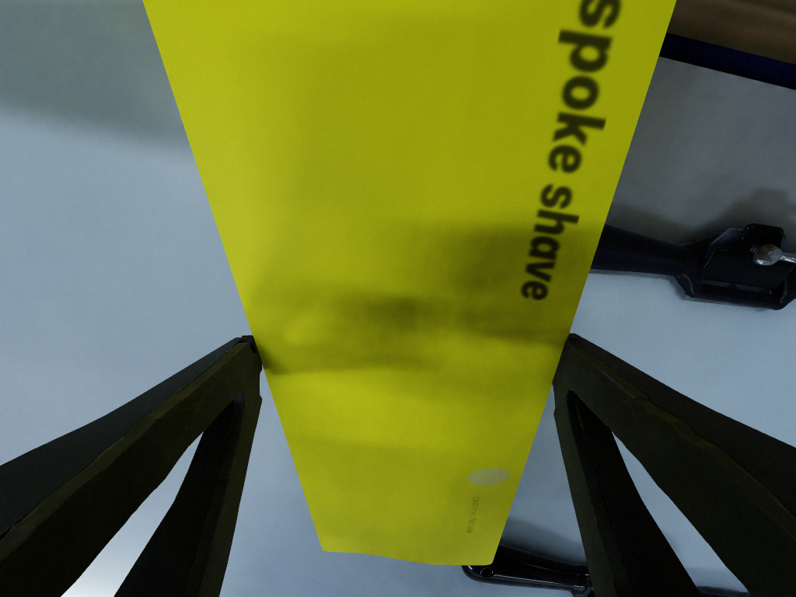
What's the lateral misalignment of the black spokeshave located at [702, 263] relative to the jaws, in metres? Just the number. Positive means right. 0.153
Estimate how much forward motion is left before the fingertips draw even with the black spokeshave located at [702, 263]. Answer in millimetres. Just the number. 101
